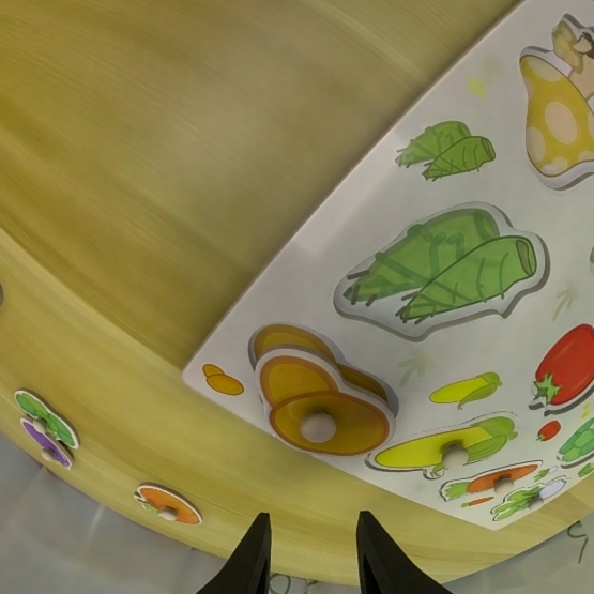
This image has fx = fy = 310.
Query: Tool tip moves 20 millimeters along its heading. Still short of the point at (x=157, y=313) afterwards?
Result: yep
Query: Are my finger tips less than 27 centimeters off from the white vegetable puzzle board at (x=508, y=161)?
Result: yep
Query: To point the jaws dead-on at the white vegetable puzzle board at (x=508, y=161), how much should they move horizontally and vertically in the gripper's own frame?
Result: right by 58 millimeters and up by 115 millimeters
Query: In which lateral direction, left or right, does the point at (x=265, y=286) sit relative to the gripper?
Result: left
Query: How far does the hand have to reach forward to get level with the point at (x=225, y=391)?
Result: 43 millimeters
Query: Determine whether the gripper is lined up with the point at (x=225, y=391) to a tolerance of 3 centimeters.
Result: nope
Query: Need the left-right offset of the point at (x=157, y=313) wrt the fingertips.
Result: left by 61 millimeters
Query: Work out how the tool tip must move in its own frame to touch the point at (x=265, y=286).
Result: left by 15 millimeters, up by 73 millimeters and forward by 29 millimeters
